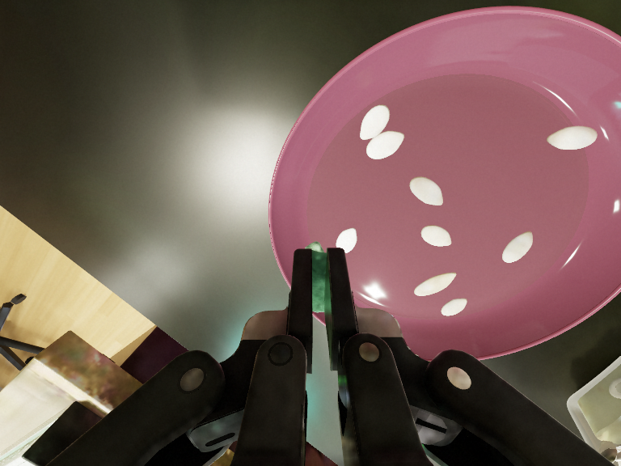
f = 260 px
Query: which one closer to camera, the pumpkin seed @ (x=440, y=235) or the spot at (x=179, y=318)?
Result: the pumpkin seed @ (x=440, y=235)
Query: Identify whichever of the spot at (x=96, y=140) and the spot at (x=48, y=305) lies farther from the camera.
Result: the spot at (x=48, y=305)
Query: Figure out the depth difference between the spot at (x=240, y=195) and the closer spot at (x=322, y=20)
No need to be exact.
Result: 2 in
